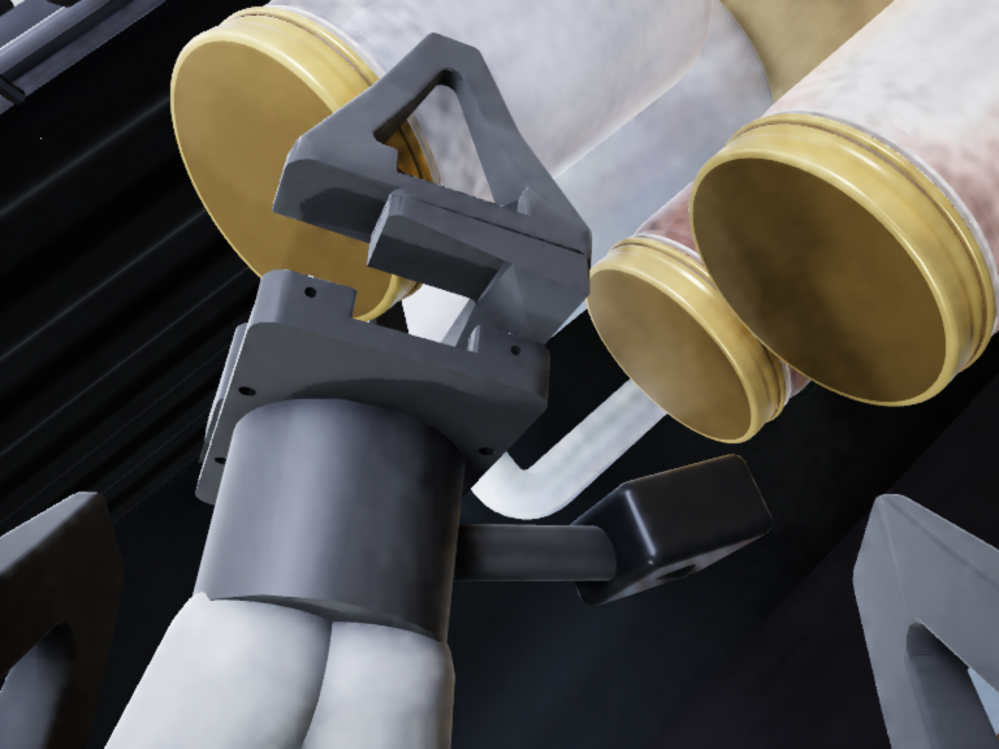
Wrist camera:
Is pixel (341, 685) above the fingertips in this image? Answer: No.
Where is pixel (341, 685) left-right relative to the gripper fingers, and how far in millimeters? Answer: For the fingers to line up with pixel (341, 685), the hand should shift 30 millimetres left.
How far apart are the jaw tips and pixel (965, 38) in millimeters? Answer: The gap between the jaw tips and pixel (965, 38) is about 208 millimetres.
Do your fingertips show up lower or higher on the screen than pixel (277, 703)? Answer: In the frame, the fingertips appear higher than pixel (277, 703).
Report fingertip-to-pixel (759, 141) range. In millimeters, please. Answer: From the end effector fingertips to pixel (759, 141) it is 170 millimetres.
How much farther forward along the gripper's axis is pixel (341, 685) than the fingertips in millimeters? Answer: The forward offset of pixel (341, 685) from the gripper's fingertips along the gripper's axis is 44 millimetres.
